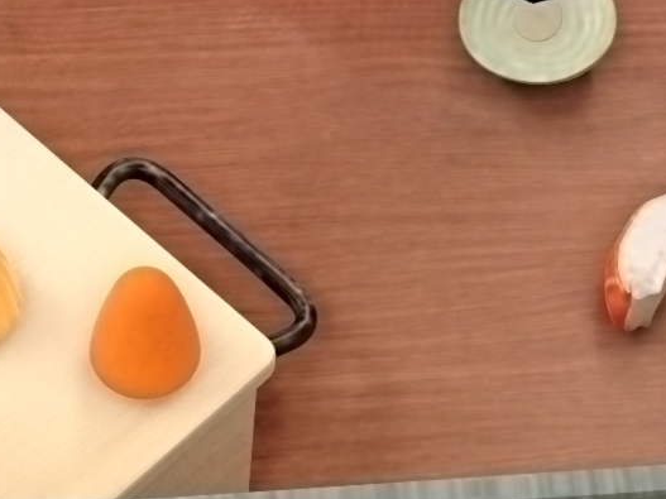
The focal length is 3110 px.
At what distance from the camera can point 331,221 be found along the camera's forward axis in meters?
1.166

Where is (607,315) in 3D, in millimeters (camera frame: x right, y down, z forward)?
(101, 24, 1150)

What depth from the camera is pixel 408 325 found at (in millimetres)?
1143

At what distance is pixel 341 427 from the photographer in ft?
3.667

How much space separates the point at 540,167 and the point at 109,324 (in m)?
0.257

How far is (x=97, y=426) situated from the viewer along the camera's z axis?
996 mm

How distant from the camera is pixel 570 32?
118.0cm

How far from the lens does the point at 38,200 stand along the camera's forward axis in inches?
41.02

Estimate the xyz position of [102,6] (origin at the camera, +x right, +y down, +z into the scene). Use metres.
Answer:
(-0.090, -0.095, 1.214)

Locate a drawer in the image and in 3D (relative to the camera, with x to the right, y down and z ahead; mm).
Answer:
(287, 288), at (-16, 14, 1102)

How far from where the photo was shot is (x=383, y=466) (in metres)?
1.110

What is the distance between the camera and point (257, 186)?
117.2cm

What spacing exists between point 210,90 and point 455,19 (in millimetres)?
103
